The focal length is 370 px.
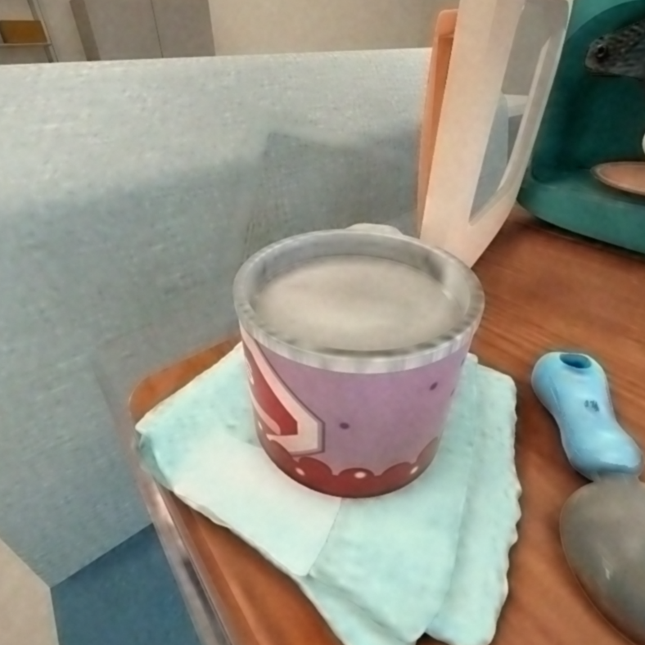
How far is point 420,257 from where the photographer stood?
0.394 feet

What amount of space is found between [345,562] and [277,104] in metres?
0.298

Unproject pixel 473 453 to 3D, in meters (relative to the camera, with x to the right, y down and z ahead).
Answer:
(0.049, 0.043, 0.126)

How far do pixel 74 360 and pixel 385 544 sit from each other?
0.712ft

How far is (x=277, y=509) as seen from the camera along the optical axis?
0.106m

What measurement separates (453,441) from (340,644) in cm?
6.4

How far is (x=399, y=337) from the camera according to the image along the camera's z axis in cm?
9.5

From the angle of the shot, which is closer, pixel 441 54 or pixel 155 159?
pixel 441 54

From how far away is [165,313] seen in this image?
253mm

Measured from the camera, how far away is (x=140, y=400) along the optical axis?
149 millimetres

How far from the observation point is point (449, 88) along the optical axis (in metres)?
0.136

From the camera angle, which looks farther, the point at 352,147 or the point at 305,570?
the point at 352,147

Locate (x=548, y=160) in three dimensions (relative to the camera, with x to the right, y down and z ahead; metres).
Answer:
(0.186, -0.135, 0.312)

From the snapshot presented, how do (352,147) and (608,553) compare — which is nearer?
(608,553)

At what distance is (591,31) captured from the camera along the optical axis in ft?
0.784

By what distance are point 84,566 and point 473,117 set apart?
41.1 centimetres

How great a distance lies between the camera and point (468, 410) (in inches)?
5.35
